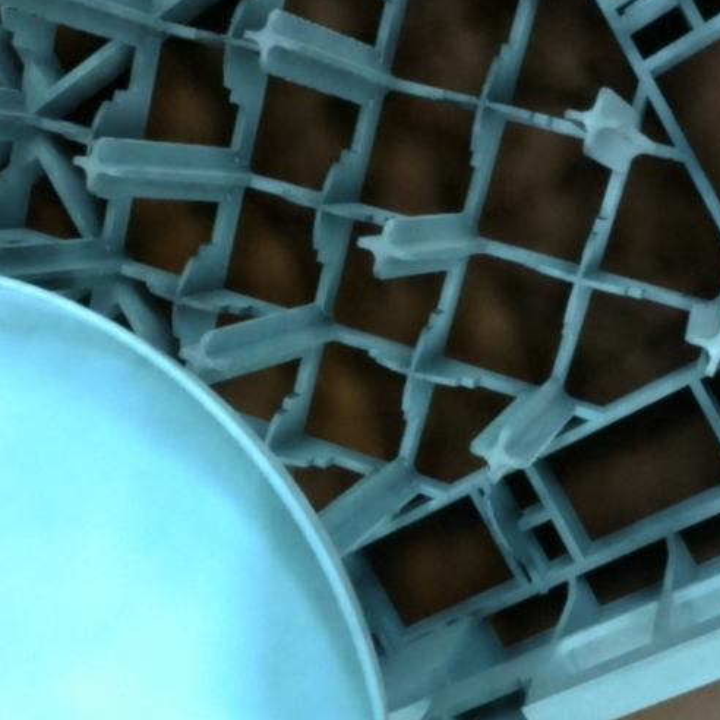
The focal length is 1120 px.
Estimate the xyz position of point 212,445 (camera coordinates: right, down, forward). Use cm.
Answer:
(-2.8, 1.6, 21.4)

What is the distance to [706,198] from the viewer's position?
0.30m

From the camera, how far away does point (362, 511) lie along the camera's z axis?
0.29 metres

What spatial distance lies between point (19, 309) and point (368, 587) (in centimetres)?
16.2

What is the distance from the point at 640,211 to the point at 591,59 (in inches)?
1.77

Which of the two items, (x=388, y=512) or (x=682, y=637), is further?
(x=388, y=512)

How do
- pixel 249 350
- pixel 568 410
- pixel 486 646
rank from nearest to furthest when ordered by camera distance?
1. pixel 249 350
2. pixel 568 410
3. pixel 486 646

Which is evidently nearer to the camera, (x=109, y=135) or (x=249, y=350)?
(x=249, y=350)

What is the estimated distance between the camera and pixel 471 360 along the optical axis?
0.34 m

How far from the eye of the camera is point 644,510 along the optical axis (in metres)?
0.33

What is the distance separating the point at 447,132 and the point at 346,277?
0.05 metres

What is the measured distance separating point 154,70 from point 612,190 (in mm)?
147

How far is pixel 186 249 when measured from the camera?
368 mm

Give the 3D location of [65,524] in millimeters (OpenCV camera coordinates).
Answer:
(-61, 34, 229)

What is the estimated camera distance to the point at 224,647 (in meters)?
0.22

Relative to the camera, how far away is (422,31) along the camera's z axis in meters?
0.34

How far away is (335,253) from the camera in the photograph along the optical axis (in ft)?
1.09

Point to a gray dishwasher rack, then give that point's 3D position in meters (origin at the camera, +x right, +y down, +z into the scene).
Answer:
(647, 653), at (0.062, 0.063, 0.237)
